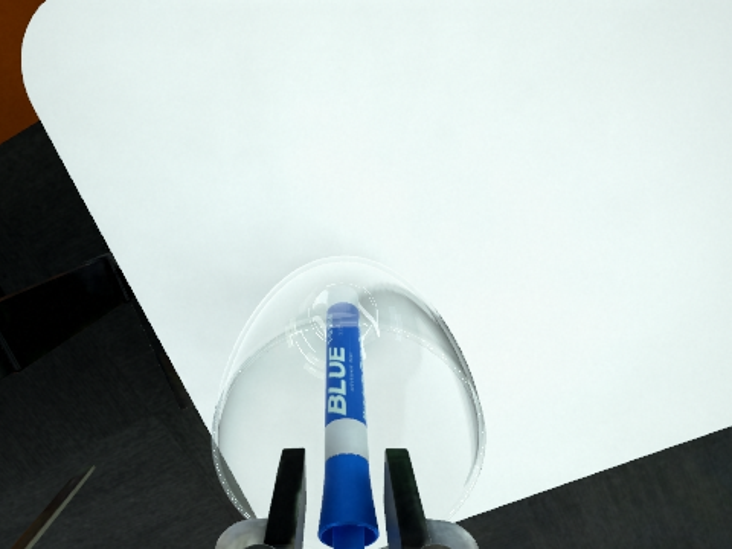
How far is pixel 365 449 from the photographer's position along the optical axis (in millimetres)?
151

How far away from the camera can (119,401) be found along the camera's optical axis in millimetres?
922

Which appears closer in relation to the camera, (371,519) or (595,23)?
(371,519)

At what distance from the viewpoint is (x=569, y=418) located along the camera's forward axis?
0.873 feet

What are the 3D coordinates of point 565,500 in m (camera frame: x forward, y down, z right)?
(1.066, 0.541, 0.471)

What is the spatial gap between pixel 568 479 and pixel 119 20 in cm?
35.4

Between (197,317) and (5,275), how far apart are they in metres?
0.881

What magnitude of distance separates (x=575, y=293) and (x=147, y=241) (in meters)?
0.234

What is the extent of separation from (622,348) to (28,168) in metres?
0.986

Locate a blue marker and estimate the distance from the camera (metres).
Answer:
(348, 429), 0.153 metres

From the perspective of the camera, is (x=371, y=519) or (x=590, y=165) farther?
(x=590, y=165)

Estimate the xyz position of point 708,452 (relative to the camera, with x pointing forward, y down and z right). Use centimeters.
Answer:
(105.3, 41.0, 78.6)

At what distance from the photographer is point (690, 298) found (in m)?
0.251

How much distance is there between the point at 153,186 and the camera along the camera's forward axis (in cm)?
21.4

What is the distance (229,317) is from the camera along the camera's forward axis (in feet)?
0.772

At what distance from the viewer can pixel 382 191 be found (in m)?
0.223

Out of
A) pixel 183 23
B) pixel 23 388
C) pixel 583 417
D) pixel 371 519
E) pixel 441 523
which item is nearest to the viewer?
pixel 441 523

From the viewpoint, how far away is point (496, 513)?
1.063 metres
